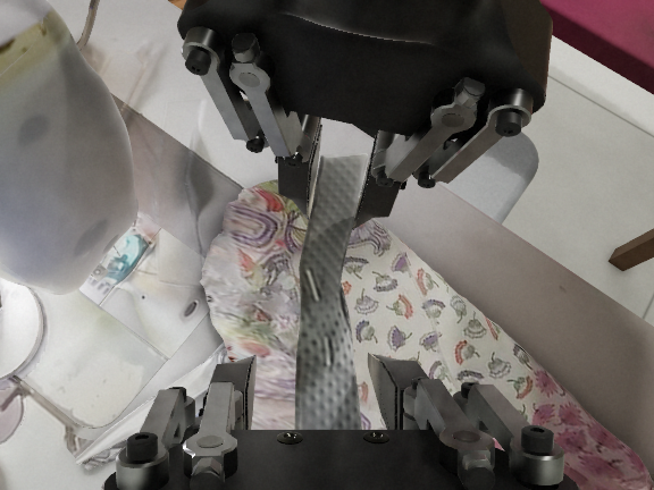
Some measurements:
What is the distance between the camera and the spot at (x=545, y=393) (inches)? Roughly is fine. 14 inches
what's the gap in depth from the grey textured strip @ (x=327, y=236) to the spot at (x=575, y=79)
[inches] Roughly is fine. 44 inches
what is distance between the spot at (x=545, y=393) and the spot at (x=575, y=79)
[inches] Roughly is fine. 47 inches
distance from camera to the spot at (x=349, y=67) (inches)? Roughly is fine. 6 inches
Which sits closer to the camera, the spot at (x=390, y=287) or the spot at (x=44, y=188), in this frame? the spot at (x=44, y=188)
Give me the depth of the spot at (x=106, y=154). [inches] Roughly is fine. 8 inches
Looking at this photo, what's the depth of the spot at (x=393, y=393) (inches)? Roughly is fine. 7 inches
